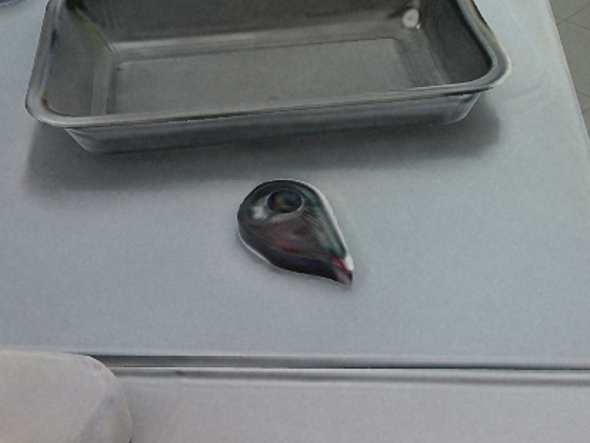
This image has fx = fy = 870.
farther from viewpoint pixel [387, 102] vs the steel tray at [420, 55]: steel tray at [420, 55]
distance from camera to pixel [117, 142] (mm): 559
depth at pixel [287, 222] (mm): 498
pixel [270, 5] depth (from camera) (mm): 690
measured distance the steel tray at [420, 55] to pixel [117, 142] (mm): 247
